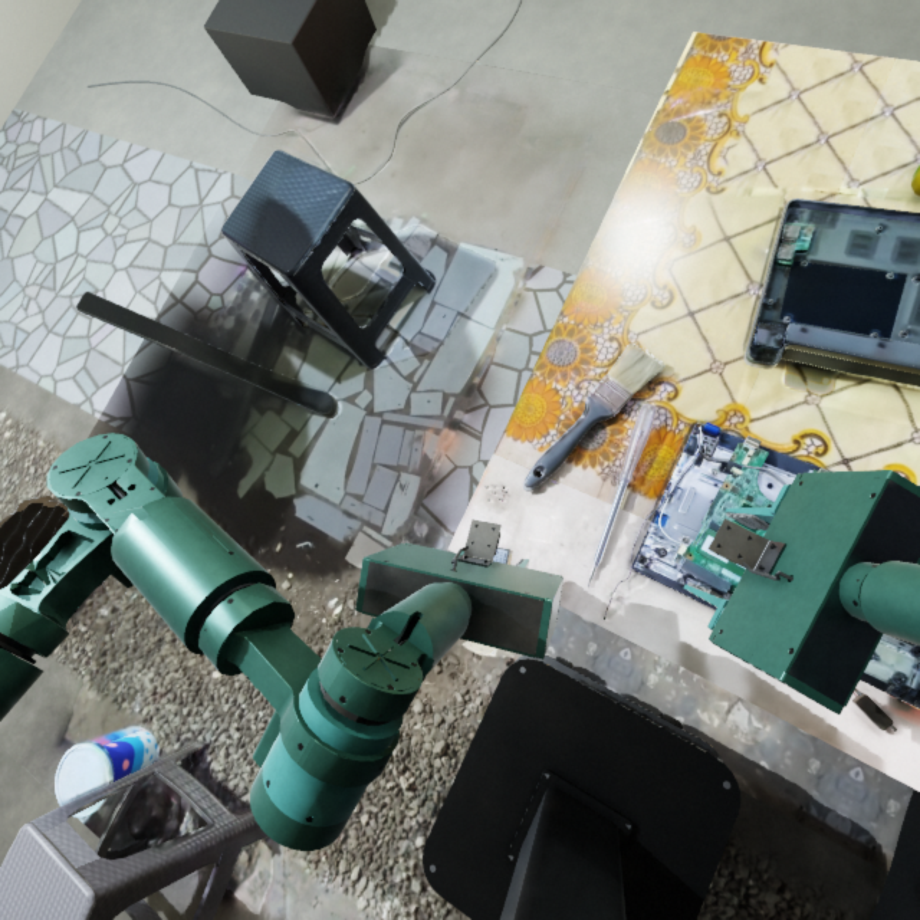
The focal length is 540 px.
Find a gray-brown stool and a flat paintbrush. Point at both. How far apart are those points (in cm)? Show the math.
Gray-brown stool: pixel (102, 890), depth ≈ 109.1 cm
Flat paintbrush: pixel (634, 364), depth ≈ 60.5 cm
Offset across the image ≈ 134.8 cm
Depth offset = 109.1 - 60.5 = 48.6 cm
Distance = sqrt(offset across the image^2 + depth offset^2) = sqrt(134.8^2 + 48.6^2) = 143.3 cm
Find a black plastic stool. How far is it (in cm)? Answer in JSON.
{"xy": [301, 212], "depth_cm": 135.0}
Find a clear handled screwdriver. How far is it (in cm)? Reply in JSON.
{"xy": [644, 414], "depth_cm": 58.1}
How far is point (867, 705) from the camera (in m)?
0.487
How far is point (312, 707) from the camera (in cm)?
25.6
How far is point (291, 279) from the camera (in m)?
1.337
